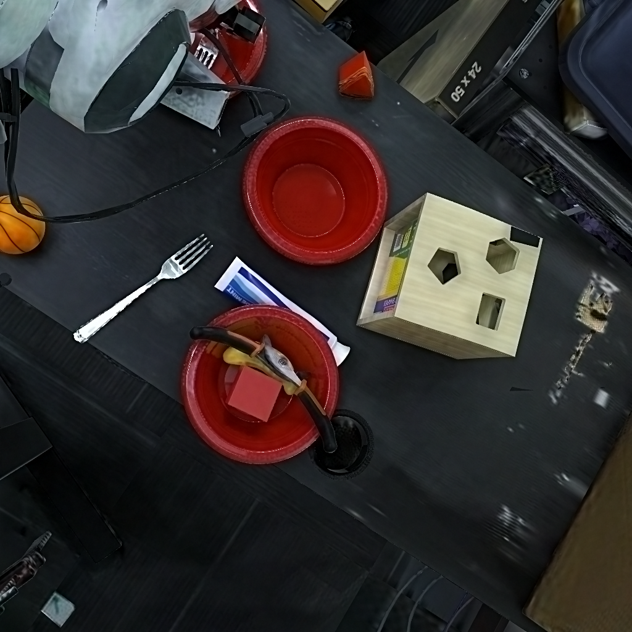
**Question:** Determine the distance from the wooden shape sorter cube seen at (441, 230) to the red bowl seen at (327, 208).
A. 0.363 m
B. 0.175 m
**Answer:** B

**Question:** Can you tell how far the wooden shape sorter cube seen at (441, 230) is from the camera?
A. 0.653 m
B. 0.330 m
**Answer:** A

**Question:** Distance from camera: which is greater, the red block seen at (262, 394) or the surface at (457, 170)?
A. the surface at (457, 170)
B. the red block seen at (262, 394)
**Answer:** A

